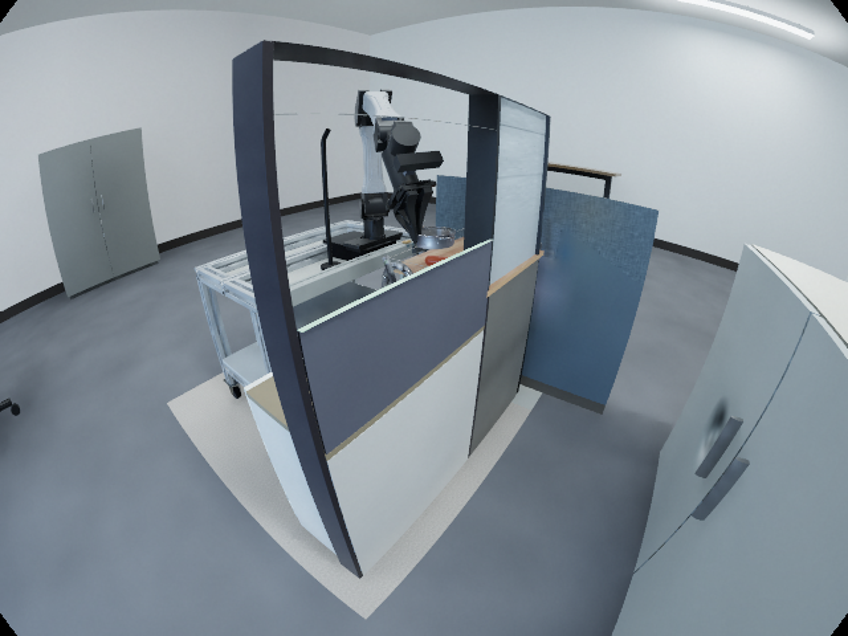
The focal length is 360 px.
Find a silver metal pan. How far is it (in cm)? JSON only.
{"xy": [432, 240], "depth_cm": 71.7}
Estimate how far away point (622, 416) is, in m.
1.080
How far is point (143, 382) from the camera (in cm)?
117.5
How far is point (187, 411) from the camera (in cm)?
106.0
